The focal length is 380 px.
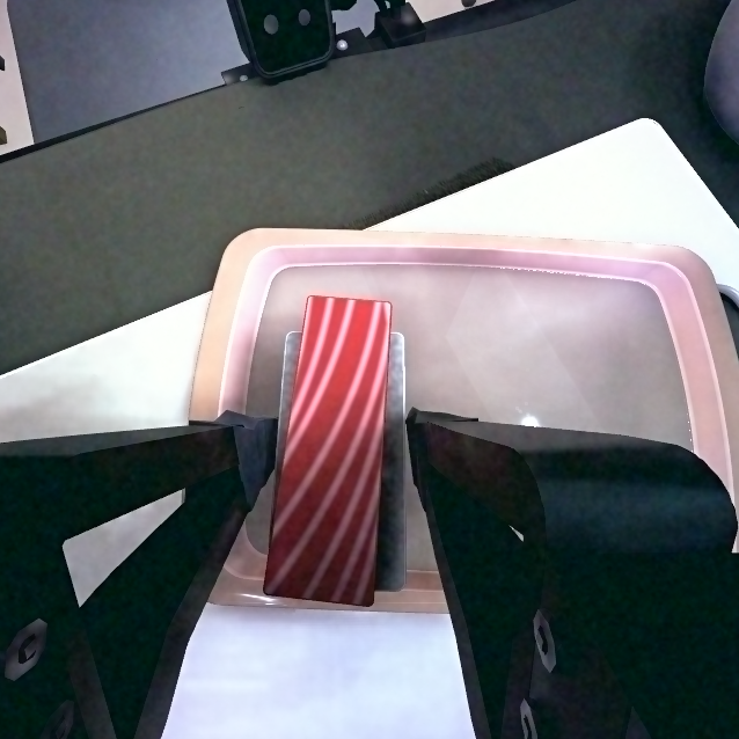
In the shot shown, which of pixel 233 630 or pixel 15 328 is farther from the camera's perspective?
pixel 15 328

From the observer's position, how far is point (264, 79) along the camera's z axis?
20.7 cm

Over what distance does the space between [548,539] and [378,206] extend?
0.18 metres

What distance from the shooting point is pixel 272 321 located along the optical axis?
16.6 cm

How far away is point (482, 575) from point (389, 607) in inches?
3.08

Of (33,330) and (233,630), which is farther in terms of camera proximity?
(33,330)

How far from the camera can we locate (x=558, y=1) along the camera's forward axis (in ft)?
0.75

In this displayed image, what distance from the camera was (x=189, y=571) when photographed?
0.07 meters

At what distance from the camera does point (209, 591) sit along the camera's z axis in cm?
7.7

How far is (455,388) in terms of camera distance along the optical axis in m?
0.16

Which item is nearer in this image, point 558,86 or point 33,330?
point 33,330

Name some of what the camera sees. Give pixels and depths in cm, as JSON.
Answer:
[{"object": "red salmon topping", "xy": [311, 507], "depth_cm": 9.2}]

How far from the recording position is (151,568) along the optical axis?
7.3 centimetres

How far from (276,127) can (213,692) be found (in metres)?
0.25

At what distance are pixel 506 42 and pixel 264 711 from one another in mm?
342

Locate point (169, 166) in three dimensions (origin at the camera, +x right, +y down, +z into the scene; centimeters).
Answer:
(-10.2, -10.4, 19.4)

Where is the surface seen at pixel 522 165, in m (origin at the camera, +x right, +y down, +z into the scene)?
(0.081, -0.108, 0.200)

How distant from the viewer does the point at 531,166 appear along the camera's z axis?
0.19m
